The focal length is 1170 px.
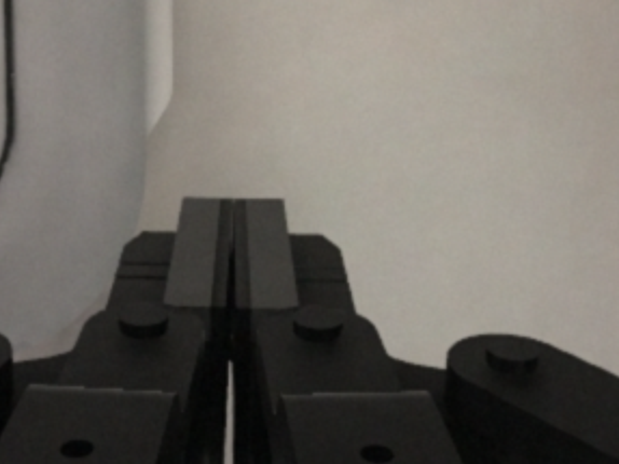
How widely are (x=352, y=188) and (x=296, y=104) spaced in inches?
1.79

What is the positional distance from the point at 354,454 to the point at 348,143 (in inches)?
17.36

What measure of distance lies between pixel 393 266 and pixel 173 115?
120mm

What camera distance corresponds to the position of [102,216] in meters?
0.191

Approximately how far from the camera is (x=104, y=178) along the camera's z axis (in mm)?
189

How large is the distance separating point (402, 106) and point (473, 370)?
1.374ft

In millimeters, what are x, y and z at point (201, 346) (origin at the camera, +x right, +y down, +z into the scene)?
(-11, 11, 115)

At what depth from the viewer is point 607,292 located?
1.777 feet

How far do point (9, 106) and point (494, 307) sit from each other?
1.254ft

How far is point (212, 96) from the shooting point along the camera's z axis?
0.518 meters

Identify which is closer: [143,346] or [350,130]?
[143,346]

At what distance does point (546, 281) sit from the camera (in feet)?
1.769

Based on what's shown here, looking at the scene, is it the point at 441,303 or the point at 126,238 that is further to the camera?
the point at 441,303

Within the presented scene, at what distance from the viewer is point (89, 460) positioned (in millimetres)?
85

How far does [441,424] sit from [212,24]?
438 millimetres

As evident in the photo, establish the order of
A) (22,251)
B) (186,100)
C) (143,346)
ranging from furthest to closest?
1. (186,100)
2. (22,251)
3. (143,346)

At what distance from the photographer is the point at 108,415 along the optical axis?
9.1 centimetres

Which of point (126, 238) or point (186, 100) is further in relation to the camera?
point (186, 100)

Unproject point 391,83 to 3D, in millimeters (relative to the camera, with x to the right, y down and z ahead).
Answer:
(36, -66, 522)

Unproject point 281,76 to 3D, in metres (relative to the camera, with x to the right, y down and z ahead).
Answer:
(-0.012, -0.069, 0.518)

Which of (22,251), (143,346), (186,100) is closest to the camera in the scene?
(143,346)

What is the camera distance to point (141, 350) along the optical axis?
0.366 feet

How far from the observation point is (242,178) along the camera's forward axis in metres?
0.524
